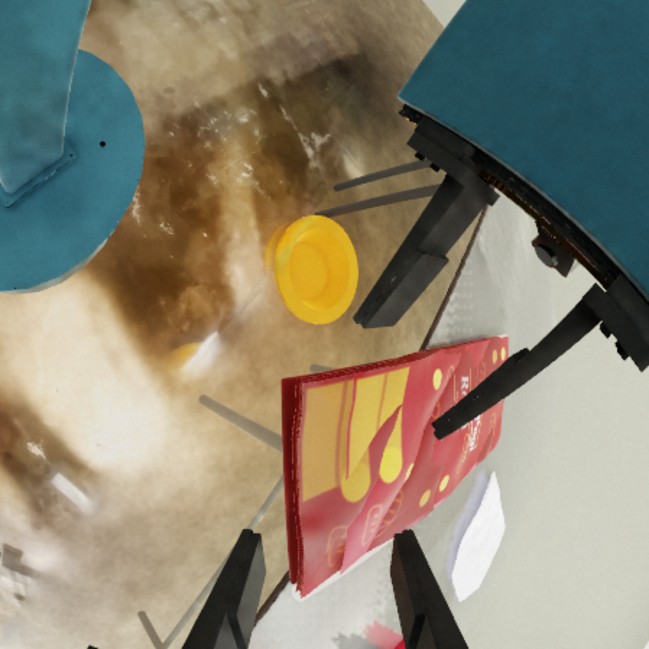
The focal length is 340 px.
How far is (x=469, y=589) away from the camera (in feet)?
1.19

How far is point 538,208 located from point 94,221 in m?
0.72

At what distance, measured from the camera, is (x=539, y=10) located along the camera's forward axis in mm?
58

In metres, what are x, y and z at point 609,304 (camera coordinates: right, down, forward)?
(0.074, -0.005, 0.065)

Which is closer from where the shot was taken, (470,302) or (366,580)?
(366,580)

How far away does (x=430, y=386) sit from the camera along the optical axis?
0.581 feet

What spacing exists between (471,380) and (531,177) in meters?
0.18

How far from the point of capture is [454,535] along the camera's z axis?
0.895 feet

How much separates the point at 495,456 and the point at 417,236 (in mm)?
323

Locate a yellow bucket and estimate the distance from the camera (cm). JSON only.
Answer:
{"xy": [310, 271], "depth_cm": 129.9}

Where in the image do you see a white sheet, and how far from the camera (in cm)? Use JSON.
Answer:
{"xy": [490, 529], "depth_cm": 37.1}

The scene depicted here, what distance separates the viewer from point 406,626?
72mm

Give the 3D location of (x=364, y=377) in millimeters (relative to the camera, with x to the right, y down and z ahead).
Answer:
(16, 21, 131)

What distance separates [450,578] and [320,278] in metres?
1.16

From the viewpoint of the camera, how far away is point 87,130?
50.0cm

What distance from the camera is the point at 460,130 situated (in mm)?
88

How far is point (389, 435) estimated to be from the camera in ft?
0.50

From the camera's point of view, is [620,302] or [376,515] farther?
[376,515]

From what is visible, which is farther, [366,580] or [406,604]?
[366,580]
